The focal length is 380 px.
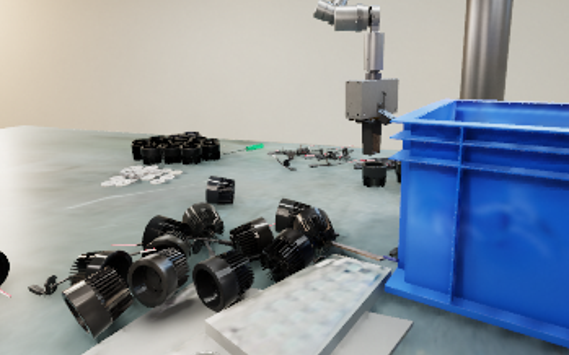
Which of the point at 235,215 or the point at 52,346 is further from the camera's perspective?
the point at 235,215

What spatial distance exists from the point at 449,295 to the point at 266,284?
227 mm

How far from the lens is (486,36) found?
114.0cm

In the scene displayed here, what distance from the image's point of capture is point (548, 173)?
0.36m

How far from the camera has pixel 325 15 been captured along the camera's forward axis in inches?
44.04

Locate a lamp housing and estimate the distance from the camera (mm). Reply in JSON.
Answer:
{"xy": [297, 254], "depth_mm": 512}

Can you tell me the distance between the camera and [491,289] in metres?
0.43

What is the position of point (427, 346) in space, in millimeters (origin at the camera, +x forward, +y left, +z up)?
(406, -148, -170)

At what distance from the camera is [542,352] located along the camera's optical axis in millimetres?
392

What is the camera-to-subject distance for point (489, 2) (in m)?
1.11

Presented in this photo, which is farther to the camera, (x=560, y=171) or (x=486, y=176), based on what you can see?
(x=486, y=176)

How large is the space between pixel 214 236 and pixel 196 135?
30.47 inches

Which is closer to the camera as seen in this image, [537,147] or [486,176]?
[537,147]

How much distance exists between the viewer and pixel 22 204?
0.85m

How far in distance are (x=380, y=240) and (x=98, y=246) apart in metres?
0.46

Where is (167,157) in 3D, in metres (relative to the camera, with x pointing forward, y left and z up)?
(1.147, 0.348, 0.068)

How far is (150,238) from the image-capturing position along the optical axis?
578 mm

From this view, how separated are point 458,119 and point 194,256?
19.20 inches
